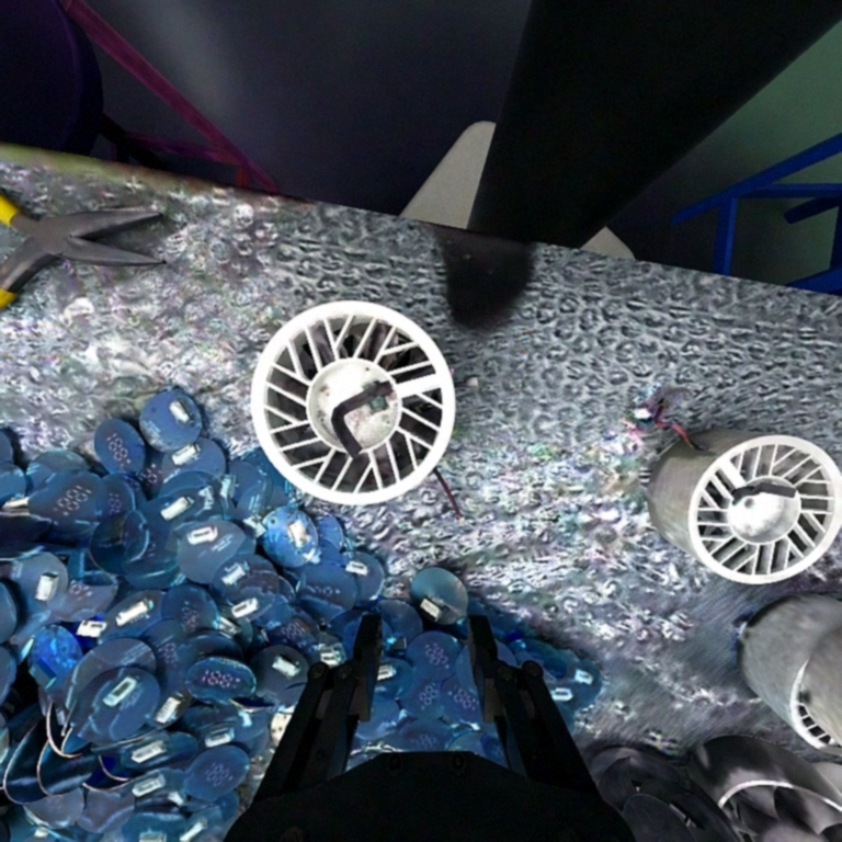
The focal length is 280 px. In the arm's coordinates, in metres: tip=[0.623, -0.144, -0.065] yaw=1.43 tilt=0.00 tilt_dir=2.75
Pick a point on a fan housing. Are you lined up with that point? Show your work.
Fan housing: at (786, 653)
Spot straight below the gripper: (423, 576)
Error right in the picture ≈ 0.196 m
Error up in the picture ≈ -0.033 m
Picture right, in the arm's axes = (cos(yaw), sin(yaw)) = (cos(1.43), sin(1.43)) = (0.140, 0.990)
Picture up, in the arm's axes = (-sin(yaw), cos(yaw)) = (-0.990, 0.140)
Move = error right × picture right + error up × picture up = 0.196 × (0.140, 0.990) + (-0.033) × (-0.990, 0.140) = (0.060, 0.189) m
New position = tip + move = (0.623, -0.144) + (0.060, 0.189) = (0.683, 0.045) m
Length of the move = √(0.060² + 0.189²) = 0.198 m
Lined up (within 0.02 m)? 0.198 ≥ 0.02, so no
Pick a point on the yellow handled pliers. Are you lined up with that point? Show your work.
Yellow handled pliers: at (30, 254)
Spot straight below the gripper: (423, 576)
Error right in the picture ≈ -0.197 m
Error up in the picture ≈ 0.175 m
Picture right, in the arm's axes = (cos(yaw), sin(yaw)) = (cos(1.43), sin(1.43)) = (0.140, 0.990)
Picture up, in the arm's axes = (-sin(yaw), cos(yaw)) = (-0.990, 0.140)
Move = error right × picture right + error up × picture up = -0.197 × (0.140, 0.990) + 0.175 × (-0.990, 0.140) = (-0.201, -0.171) m
New position = tip + move = (0.623, -0.144) + (-0.201, -0.171) = (0.422, -0.315) m
Length of the move = √((-0.201)² + (-0.171)²) = 0.264 m
Lined up (within 0.02 m)? 0.264 ≥ 0.02, so no
